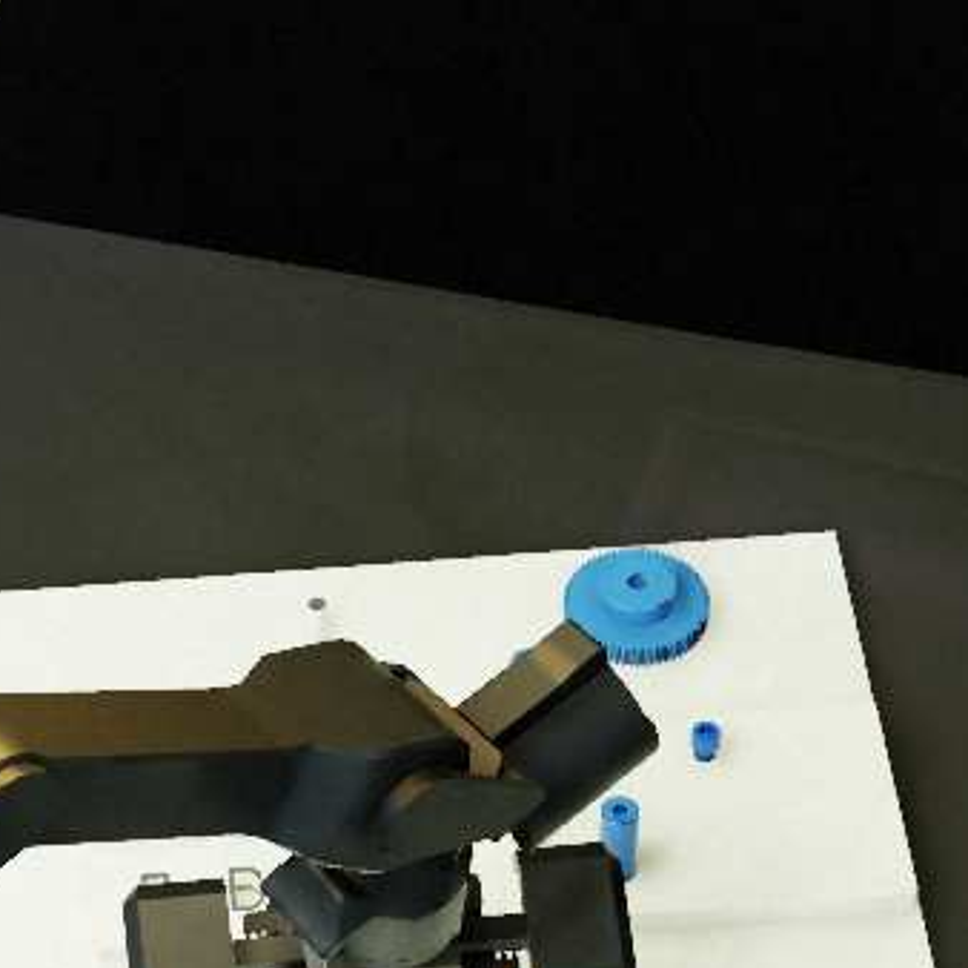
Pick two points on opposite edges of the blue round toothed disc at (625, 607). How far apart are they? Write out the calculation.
True span ≈ 6.2 cm
Edge pixels: (564, 607), (709, 607)
Span in pixels = 709 - 564 = 145 px
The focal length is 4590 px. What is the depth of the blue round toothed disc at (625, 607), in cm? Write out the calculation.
Distance from the camera = focal length · true span / span in pixels = 4590 · 6.2 / 145 = 196.3 cm
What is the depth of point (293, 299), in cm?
213.0
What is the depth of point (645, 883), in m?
1.859
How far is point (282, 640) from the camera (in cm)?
197.6
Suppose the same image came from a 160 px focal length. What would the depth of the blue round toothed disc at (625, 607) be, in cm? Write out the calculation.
Distance from the camera = focal length · true span / span in pixels = 160 · 6.2 / 145 = 6.8 cm
